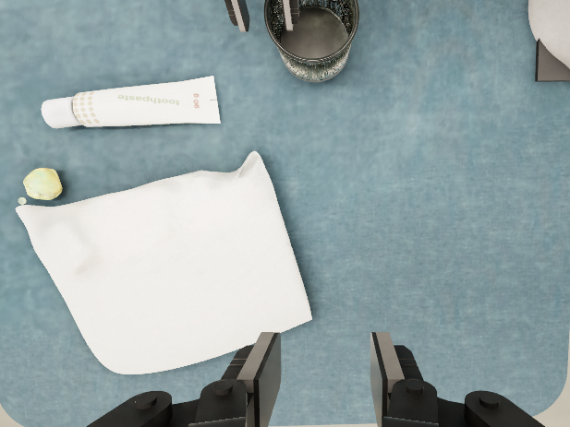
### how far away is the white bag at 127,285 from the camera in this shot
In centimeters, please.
48.9 cm

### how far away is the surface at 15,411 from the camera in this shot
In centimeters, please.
56.1 cm

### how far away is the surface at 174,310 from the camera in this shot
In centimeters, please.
48.5 cm

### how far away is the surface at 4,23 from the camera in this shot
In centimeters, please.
50.6 cm

